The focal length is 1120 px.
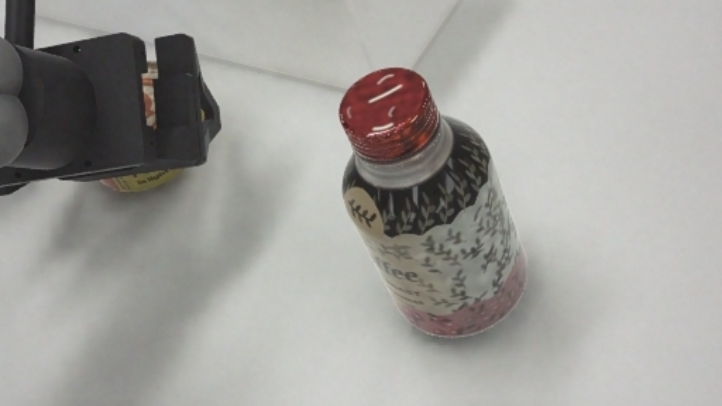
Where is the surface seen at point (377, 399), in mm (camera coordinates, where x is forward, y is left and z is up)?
(511, -7, -90)

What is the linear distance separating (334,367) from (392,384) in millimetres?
32

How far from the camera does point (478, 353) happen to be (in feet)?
1.671

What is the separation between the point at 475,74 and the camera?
0.619 m

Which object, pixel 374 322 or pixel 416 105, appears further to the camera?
pixel 374 322

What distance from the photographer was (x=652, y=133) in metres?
0.556

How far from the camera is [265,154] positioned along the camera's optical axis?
632 mm

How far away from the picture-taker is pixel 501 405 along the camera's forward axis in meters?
0.490

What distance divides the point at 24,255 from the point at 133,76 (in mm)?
159

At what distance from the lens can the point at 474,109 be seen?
60.3 centimetres

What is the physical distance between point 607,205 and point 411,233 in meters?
0.132

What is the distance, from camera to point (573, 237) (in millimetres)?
532

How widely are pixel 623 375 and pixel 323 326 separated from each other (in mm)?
147

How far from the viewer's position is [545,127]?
580 mm

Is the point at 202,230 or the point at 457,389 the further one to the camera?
the point at 202,230

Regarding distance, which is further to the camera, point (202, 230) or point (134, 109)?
point (202, 230)

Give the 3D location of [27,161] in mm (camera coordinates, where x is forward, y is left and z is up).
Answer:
(523, 155, 19)
